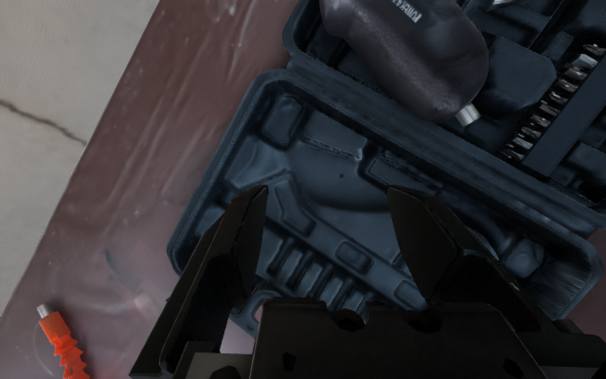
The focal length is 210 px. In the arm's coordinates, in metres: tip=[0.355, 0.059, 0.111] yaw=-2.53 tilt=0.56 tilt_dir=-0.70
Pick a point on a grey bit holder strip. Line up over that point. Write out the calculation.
Grey bit holder strip: at (562, 127)
Going straight down, the gripper lands at: (333, 184)
Gap right in the picture ≈ 0.137 m
Gap up in the picture ≈ 0.037 m
Picture right, in the arm's axes = (cos(yaw), sin(yaw)) = (cos(-2.53), sin(-2.53)) = (-0.819, -0.574)
Picture up, in the arm's axes = (-sin(yaw), cos(yaw)) = (0.574, -0.819)
Move = gap right * picture right + gap up * picture up = 0.137 * (-0.819, -0.574) + 0.037 * (0.574, -0.819) = (-0.091, -0.109) m
Goal = tip + move = (0.355, 0.059) + (-0.091, -0.109) = (0.264, -0.050) m
Length of the move = sqrt((-0.091)^2 + (-0.109)^2) = 0.142 m
Lined up to begin with (within 0.02 m)? 0.142 >= 0.02, so no
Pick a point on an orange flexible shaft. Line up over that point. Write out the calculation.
Orange flexible shaft: at (48, 325)
Going straight down, the gripper lands at: (333, 184)
Gap right in the picture ≈ -0.299 m
Gap up in the picture ≈ -0.155 m
Picture right, in the arm's axes = (cos(yaw), sin(yaw)) = (cos(-2.53), sin(-2.53)) = (-0.819, -0.574)
Picture up, in the arm's axes = (-sin(yaw), cos(yaw)) = (0.574, -0.819)
Move = gap right * picture right + gap up * picture up = -0.299 * (-0.819, -0.574) + (-0.155) * (0.574, -0.819) = (0.156, 0.299) m
Goal = tip + move = (0.355, 0.059) + (0.156, 0.299) = (0.511, 0.358) m
Length of the move = sqrt(0.156^2 + 0.299^2) = 0.337 m
Lined up to begin with (within 0.02 m)? 0.337 >= 0.02, so no
